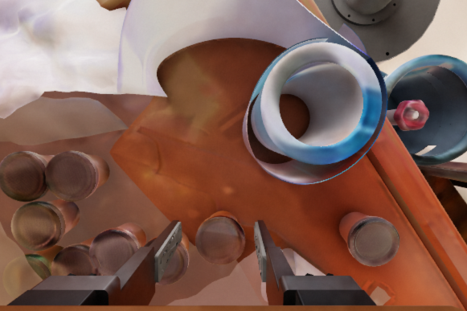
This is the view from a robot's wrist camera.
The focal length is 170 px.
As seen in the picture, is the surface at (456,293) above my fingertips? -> No.
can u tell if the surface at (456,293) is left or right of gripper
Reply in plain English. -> With the gripper as reference, the surface at (456,293) sits to the right.
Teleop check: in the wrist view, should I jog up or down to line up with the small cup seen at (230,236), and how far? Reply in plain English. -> The vertical component of the small cup seen at (230,236)'s offset from the gripper axis, in the wrist image, is 1.1 centimeters down.
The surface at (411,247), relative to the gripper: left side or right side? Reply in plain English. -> To bring the tool in line with the surface at (411,247), nudge it right.
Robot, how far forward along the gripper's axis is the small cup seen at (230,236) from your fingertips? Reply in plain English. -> Along where the gripper points, the separation between its tips and the small cup seen at (230,236) is 1.2 centimeters.
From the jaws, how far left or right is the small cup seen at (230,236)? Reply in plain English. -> The TCP must translate sideways to align with the small cup seen at (230,236), by 0.9 centimeters to the right.
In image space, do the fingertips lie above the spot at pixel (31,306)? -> Yes.
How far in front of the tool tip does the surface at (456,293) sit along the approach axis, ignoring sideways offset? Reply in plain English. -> Measured along the approach axis, the fingertips are short of the surface at (456,293) by 3.5 centimeters.
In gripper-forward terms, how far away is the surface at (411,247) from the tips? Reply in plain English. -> The surface at (411,247) lies ahead of the gripper tips, along the gripper axis, by 3.6 centimeters.
